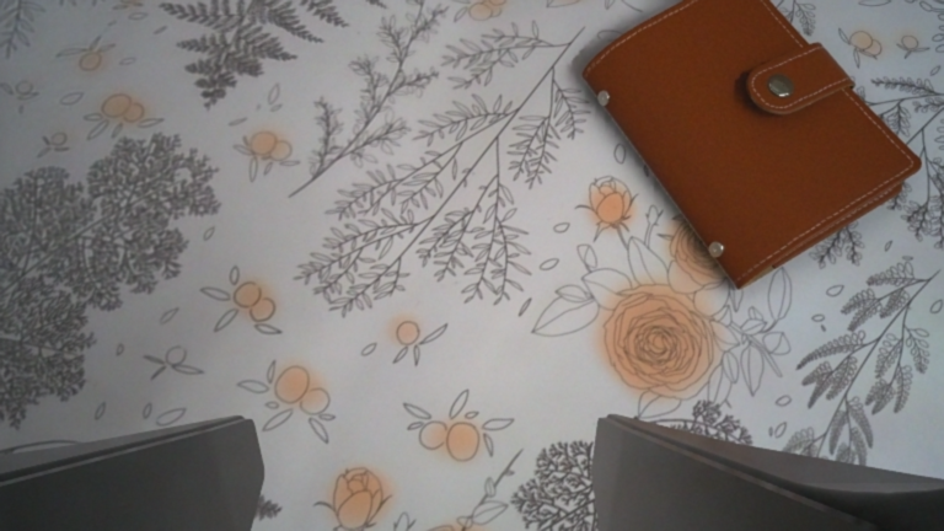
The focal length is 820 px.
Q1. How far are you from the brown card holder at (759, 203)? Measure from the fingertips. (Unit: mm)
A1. 209

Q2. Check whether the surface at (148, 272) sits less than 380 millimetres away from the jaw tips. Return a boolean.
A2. true

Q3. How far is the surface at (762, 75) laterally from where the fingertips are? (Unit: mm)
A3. right 113

